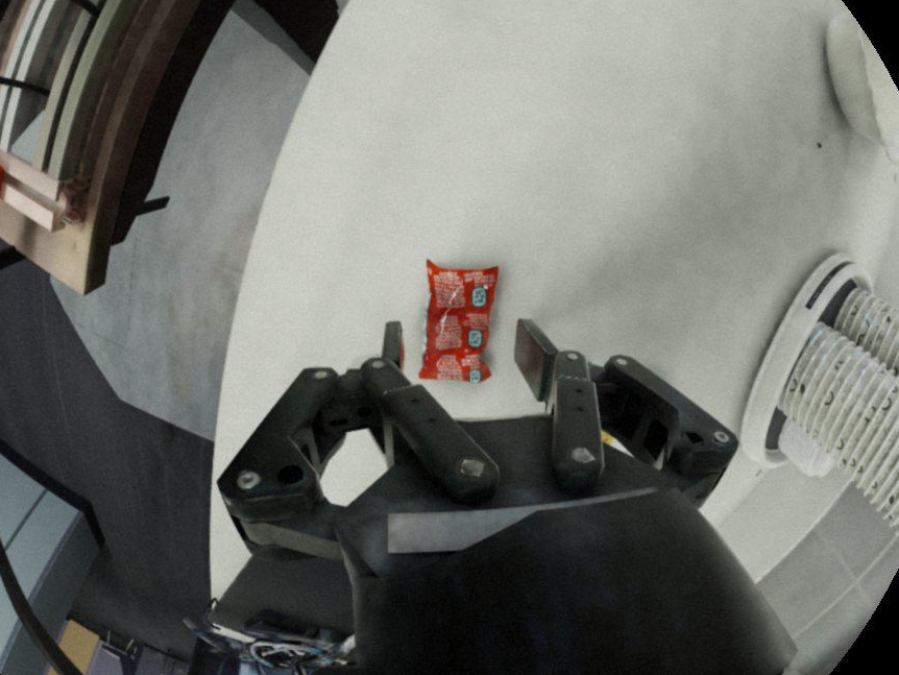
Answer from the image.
(1) Which is the shorter reach from the fingertips, the red sauce packet located at (x=444, y=338) or the point at (x=775, y=262)? Answer in a sentence.
Solution: Of the red sauce packet located at (x=444, y=338) and the point at (x=775, y=262), the one with less distance to the fingertips is the red sauce packet located at (x=444, y=338).
(2) Using the camera on my hand, how far up or down is the point at (x=232, y=434) from where I point? Answer in a sentence.
Solution: Looking through the wrist camera, the vertical separation between the gripper's forward line and the point at (x=232, y=434) is 80 millimetres down.
(3) you need to point at the point at (x=594, y=193) - up or down in your camera picture? Answer in a sentence.
Solution: In the camera picture, the jaws need to travel toward the point at (x=594, y=193) by going up.
